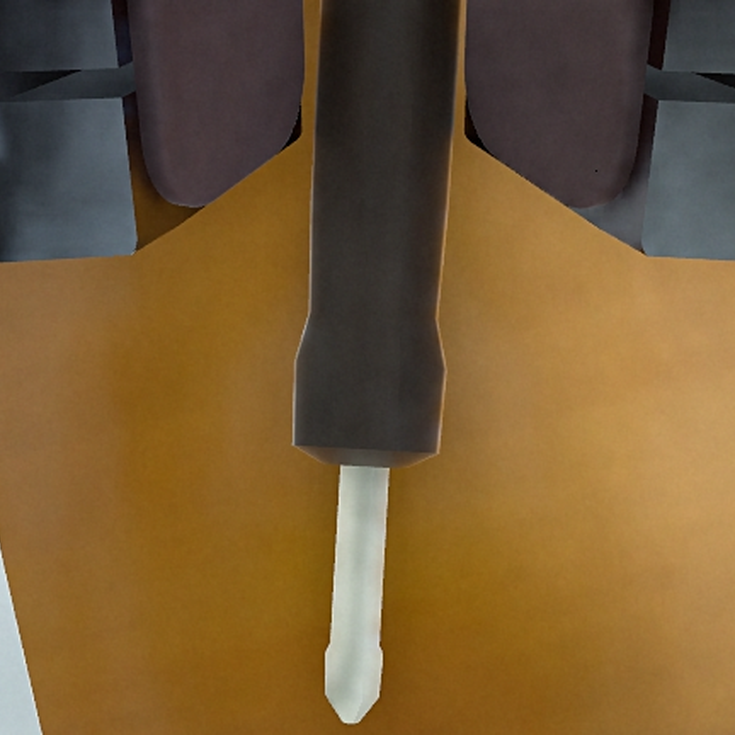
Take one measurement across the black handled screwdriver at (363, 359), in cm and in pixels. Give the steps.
Actual span ≈ 1.8 cm
Endpoints: (296, 356), (445, 363)
Span in the image = √((445 − 296)² + (363 − 356)²) = 149 px
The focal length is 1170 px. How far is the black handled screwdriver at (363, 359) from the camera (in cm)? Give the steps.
Distance = focal length × actual span / span in the image = 1170 × 1.8 / 149 = 14.1 cm
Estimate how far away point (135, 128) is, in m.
0.11
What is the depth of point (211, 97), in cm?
11.3
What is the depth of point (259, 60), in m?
0.12
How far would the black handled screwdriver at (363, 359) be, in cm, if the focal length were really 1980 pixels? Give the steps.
Distance = focal length × actual span / span in the image = 1980 × 1.8 / 149 = 23.9 cm
